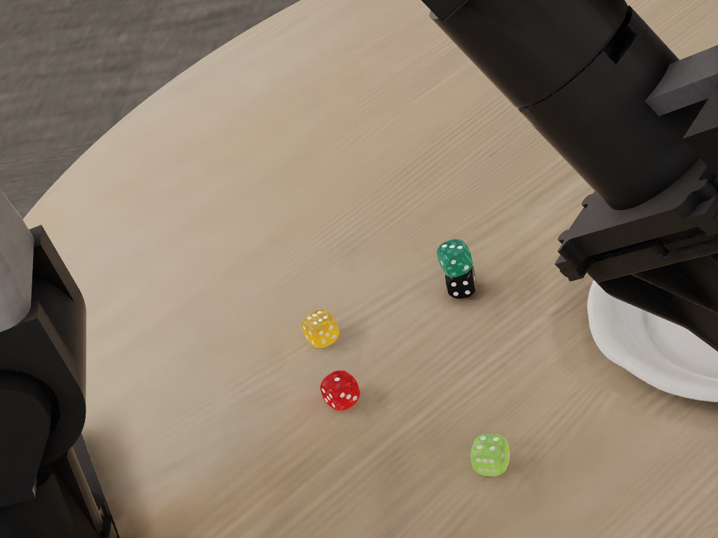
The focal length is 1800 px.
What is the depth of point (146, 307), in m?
0.957
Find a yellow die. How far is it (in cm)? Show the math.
Position in the image: (322, 334)
Edges: (312, 311), (328, 345)
Span in the image = sqrt((328 - 312)**2 + (345 - 311)**2) = 38 px
True span ~ 1.9 cm
Depth = focal length * true span / span in the image = 1800 * 1.9 / 38 = 90.0 cm
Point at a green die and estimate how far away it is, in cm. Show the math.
Position in the image: (455, 257)
Edges: (448, 240), (460, 275)
Span in the image = sqrt((460 - 448)**2 + (275 - 240)**2) = 37 px
True span ~ 1.9 cm
Depth = focal length * true span / span in the image = 1800 * 1.9 / 37 = 92.4 cm
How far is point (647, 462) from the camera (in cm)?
78.1
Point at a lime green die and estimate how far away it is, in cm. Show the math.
Position in the image: (484, 452)
Edges: (490, 433), (490, 476)
Span in the image = 476 - 433 = 43 px
True span ~ 1.9 cm
Depth = focal length * true span / span in the image = 1800 * 1.9 / 43 = 79.5 cm
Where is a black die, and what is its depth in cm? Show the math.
Position in the image: (458, 286)
Edges: (446, 286), (475, 280)
Span in the image = sqrt((475 - 446)**2 + (286 - 280)**2) = 30 px
True span ~ 1.5 cm
Depth = focal length * true span / span in the image = 1800 * 1.5 / 30 = 90.0 cm
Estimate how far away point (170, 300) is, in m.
0.957
